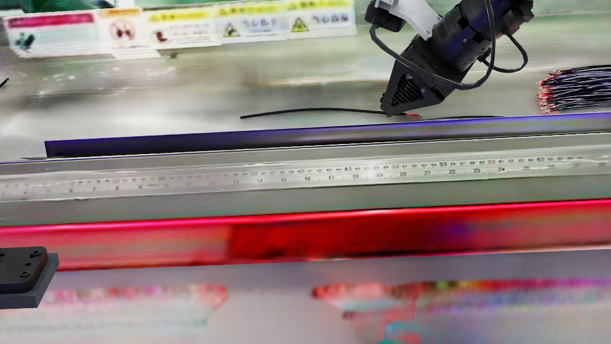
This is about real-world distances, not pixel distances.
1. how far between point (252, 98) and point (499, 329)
approx. 1.3 feet
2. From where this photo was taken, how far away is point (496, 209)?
approx. 4.5 feet
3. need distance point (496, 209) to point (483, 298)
approx. 0.4 feet
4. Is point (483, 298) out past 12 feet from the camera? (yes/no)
no
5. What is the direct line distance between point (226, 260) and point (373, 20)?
approx. 1.0 feet
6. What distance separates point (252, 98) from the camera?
approx. 5.2 feet
